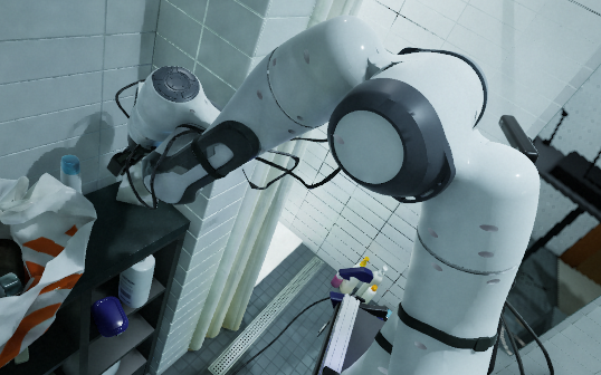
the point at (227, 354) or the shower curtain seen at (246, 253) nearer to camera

The shower curtain seen at (246, 253).

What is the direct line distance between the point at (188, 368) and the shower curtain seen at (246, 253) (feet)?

Around 2.1 feet.

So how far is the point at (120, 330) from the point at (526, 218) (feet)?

Around 3.3 feet.

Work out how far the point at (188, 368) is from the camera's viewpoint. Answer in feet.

Around 5.3 feet.

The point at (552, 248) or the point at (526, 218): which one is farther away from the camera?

The point at (552, 248).

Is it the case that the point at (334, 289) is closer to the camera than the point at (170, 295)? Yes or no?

No.

